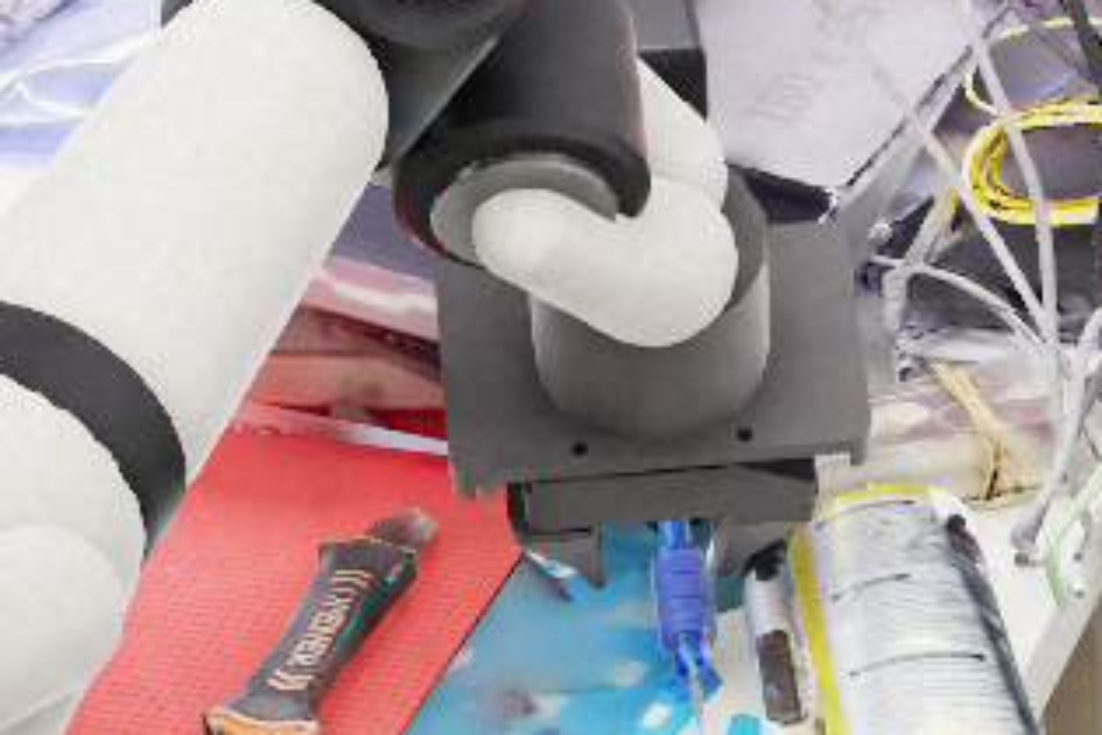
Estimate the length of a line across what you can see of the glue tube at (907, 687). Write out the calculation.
Actual size ≈ 5.0 cm
Endpoints: (822, 706), (1017, 664)
Size in pixels = √((1017 − 822)² + (706 − 664)²) = 199 px
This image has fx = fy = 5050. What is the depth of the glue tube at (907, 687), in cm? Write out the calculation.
Depth = focal length × actual size / size in pixels = 5050 × 5.0 / 199 = 126.9 cm
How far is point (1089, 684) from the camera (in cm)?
139.6
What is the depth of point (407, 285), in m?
1.36
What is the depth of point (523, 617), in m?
1.33
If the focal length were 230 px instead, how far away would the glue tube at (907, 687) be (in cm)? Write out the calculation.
Depth = focal length × actual size / size in pixels = 230 × 5.0 / 199 = 5.8 cm
